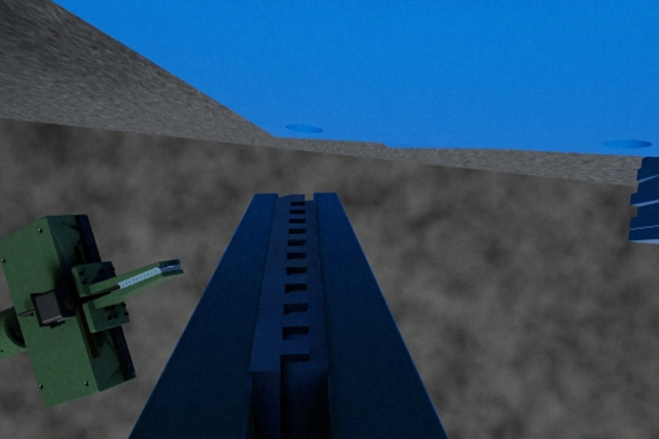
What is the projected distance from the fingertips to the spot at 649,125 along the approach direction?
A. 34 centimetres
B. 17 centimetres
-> A
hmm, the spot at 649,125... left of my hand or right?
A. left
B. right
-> B
